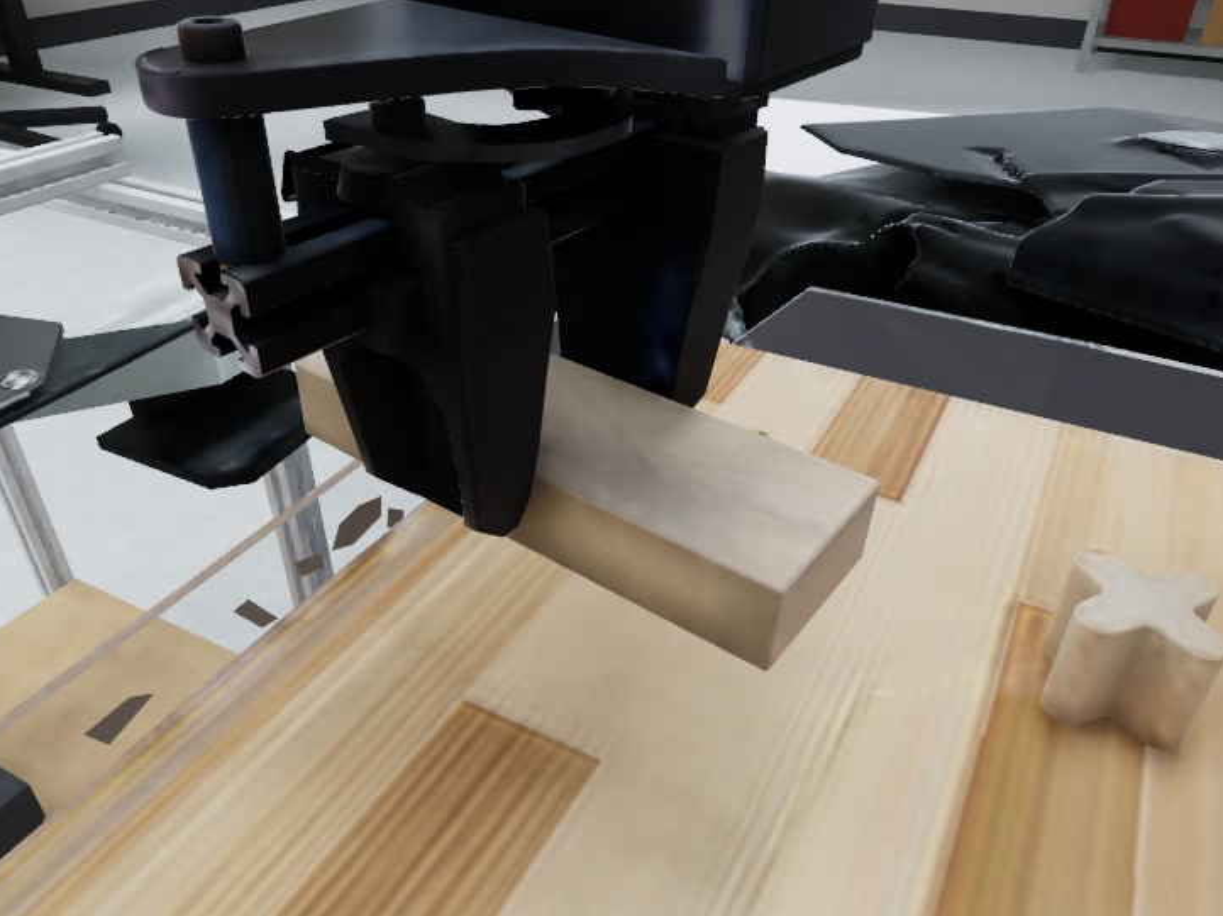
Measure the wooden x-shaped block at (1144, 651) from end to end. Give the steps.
Real size ≈ 3.4 cm
Opposite edges: (1048, 625), (1219, 672)
Size in pixels = √((1219 - 1048)² + (672 - 625)²) = 177 px
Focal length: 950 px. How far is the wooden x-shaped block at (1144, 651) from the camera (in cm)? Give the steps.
Distance from the camera = focal length · real size / size in pixels = 950 · 3.4 / 177 = 18.2 cm
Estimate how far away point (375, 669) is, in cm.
19.5
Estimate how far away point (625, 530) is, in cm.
12.4
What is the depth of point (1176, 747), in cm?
18.0
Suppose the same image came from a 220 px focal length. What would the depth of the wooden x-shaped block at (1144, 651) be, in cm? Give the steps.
Distance from the camera = focal length · real size / size in pixels = 220 · 3.4 / 177 = 4.2 cm
